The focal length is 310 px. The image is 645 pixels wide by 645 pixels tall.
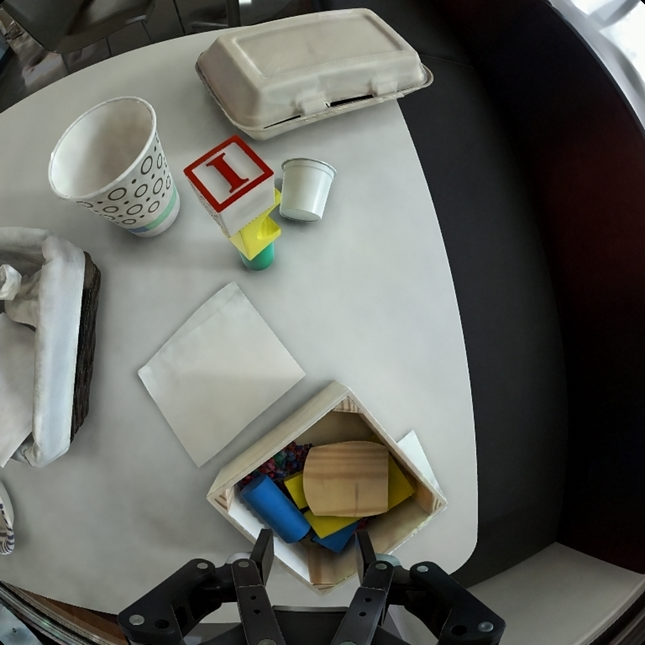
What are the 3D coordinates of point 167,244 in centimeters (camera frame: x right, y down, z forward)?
(-14.4, -7.2, 26.0)

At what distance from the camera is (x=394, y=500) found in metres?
0.235

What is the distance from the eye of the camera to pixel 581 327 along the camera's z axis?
21.65 inches

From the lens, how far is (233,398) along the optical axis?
0.255 m

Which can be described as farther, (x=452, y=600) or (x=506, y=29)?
(x=506, y=29)

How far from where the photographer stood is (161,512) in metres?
0.236

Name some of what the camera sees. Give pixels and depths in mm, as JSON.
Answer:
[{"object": "patterned paper cup", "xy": [112, 148], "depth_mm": 193}, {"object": "white takeout container", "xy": [270, 91], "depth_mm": 208}, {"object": "wooden block", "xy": [346, 479], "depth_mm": 229}, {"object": "small white container", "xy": [305, 199], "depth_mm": 240}, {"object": "napkin", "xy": [207, 388], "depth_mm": 252}]

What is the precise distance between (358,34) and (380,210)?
0.664ft

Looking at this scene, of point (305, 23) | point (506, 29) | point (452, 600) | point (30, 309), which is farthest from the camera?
point (506, 29)

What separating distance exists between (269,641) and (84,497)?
0.296 meters

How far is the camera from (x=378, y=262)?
0.284 metres

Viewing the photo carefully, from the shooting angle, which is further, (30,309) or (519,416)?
(519,416)

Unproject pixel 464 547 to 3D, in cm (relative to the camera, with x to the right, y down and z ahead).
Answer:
(16.6, 26.2, 27.2)

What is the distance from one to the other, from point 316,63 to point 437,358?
0.991ft

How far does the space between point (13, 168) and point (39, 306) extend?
305mm

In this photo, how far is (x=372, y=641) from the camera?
2.58 inches

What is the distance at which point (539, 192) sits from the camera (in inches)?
23.56

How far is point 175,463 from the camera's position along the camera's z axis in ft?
0.799
